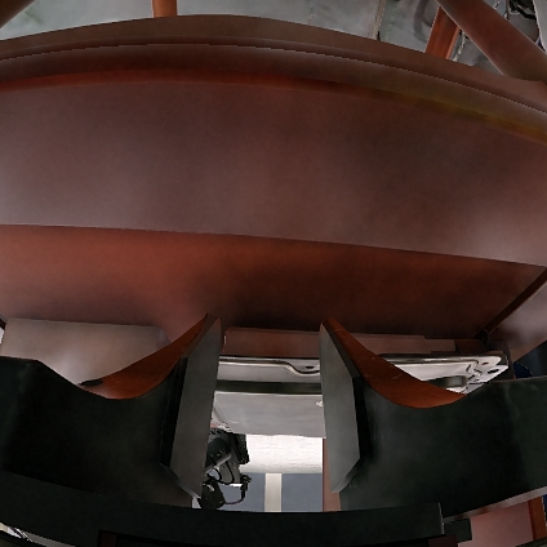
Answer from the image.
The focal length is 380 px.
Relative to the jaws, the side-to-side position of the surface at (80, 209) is 6.0 cm left.
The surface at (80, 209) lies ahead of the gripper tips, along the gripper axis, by 0.6 cm.
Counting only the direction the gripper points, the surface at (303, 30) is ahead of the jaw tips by 8.2 cm.
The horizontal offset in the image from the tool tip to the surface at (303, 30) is 1.3 cm right.
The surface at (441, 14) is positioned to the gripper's right.
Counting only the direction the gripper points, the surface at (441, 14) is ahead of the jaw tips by 28.7 cm.
